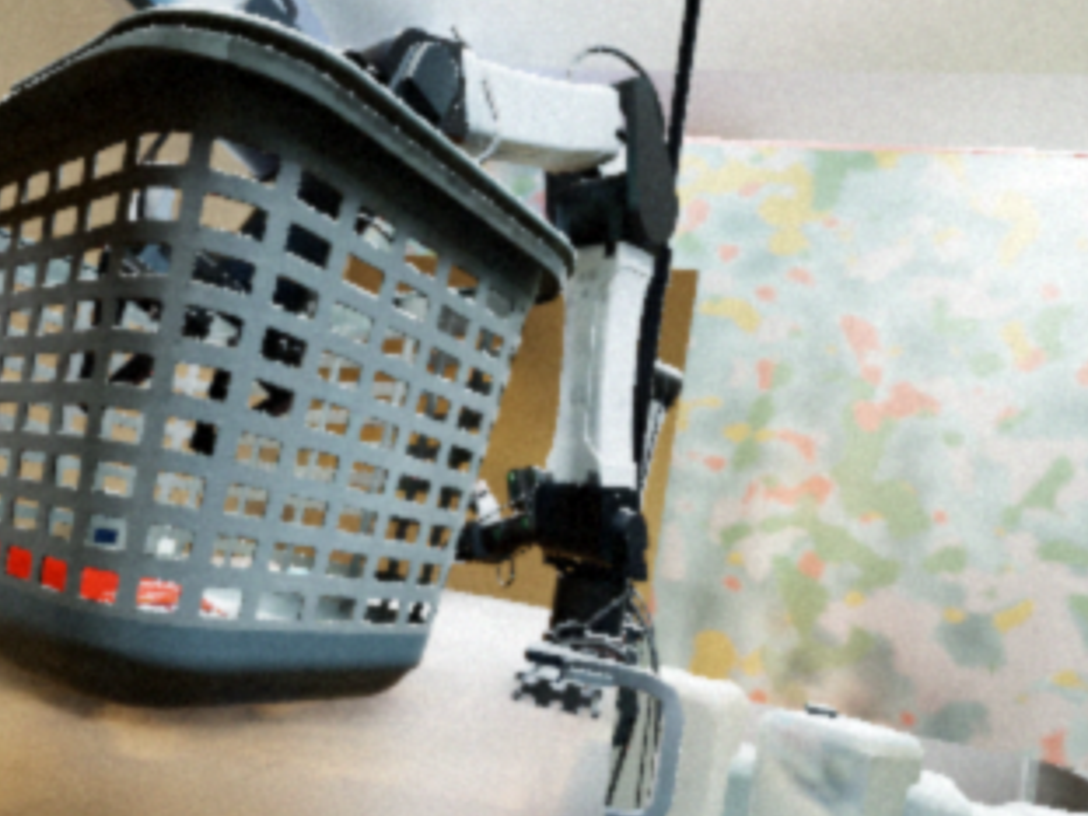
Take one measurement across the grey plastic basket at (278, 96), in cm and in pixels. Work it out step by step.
True span: about 29.0 cm
Edge pixels: (43, 682), (299, 31)
Apparent span = sqrt((299 - 43)^2 + (682 - 31)^2) = 700 px
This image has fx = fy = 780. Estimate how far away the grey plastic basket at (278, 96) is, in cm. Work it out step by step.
Distance from the camera = focal length * true span / apparent span = 780 * 29.0 / 700 = 32.3 cm
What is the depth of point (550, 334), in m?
1.77
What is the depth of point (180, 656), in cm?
33.2
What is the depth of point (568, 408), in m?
0.66
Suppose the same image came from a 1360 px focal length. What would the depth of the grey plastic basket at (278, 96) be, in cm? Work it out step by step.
Distance from the camera = focal length * true span / apparent span = 1360 * 29.0 / 700 = 56.3 cm
